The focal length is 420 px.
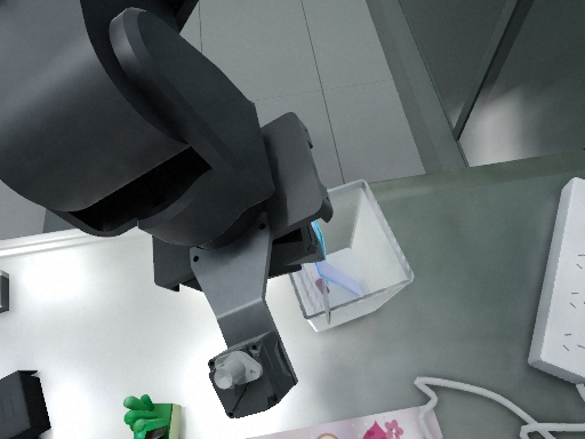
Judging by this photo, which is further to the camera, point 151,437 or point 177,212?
point 151,437

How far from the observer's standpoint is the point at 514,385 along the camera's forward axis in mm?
375

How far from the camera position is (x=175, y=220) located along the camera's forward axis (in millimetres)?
168

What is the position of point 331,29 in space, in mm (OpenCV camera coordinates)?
(166, -800, 1779)

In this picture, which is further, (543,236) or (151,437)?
(543,236)

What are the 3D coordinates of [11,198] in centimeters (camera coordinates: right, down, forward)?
(-98.5, -7.4, 148.5)

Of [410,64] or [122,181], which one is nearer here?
[122,181]

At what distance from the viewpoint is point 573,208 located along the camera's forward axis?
0.42 meters

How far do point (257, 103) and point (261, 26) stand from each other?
0.43 m

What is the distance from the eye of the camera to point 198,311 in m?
0.42

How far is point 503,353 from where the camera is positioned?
388 millimetres

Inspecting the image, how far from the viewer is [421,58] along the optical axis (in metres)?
1.66

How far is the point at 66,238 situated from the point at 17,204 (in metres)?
1.23

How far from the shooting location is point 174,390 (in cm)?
39.2

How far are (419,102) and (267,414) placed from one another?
141.7cm

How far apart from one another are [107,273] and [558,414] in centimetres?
44.7

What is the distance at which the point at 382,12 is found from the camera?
5.923 feet
